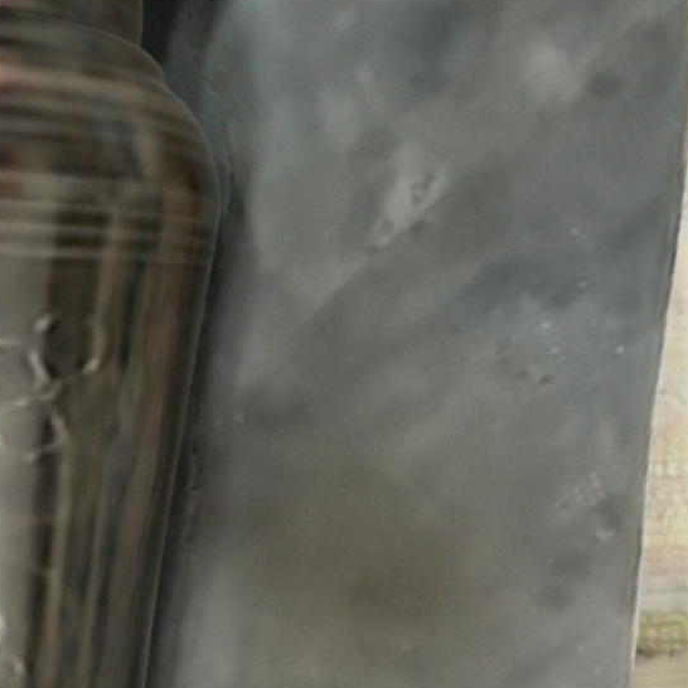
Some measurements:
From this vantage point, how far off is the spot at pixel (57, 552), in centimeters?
The camera is 17.3 centimeters from the spot at pixel (57, 552).
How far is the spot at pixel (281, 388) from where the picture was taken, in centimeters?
It's roughly 22.0 centimeters from the lens.
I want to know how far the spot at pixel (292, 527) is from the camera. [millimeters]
Looks like 227 millimeters.
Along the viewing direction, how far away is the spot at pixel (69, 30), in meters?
Roughly 0.171 meters from the viewpoint.
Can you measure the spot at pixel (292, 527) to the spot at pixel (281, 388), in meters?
I get 0.036 meters.
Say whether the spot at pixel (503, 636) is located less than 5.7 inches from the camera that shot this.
No
